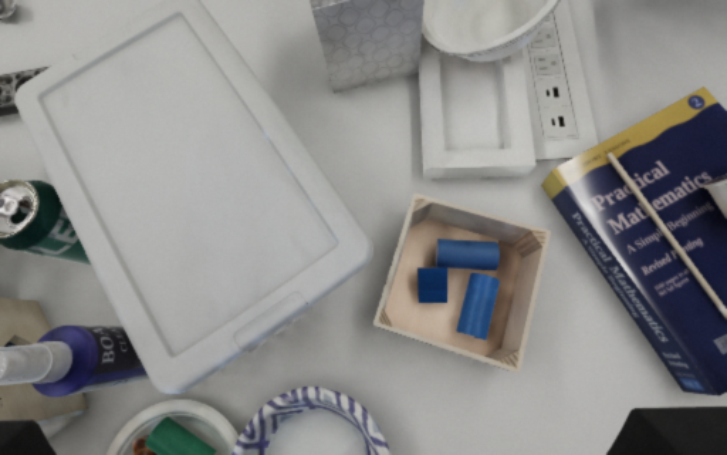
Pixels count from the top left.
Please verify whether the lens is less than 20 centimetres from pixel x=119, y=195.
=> no
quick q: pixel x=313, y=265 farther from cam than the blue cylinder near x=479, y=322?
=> no
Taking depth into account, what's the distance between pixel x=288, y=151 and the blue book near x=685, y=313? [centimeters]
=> 38.1 centimetres
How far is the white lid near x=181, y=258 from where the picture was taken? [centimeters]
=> 32.5 centimetres
